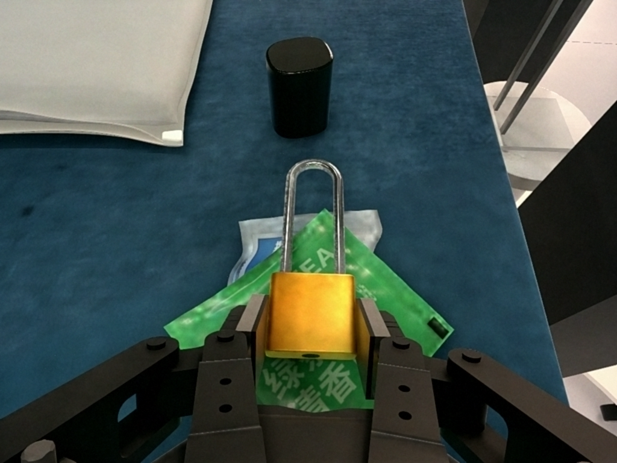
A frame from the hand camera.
Comparing the black cylinder located at (294, 91) with the yellow padlock located at (316, 318), the object at greater depth is the black cylinder.
Of the two, point (420, 208) and point (217, 387), the one nearest the camera is point (217, 387).
The range from the camera to point (341, 228) is 17.2 cm.
A straight line from the yellow padlock located at (316, 318) to the black cylinder located at (294, 91) would be 13.1 cm long.
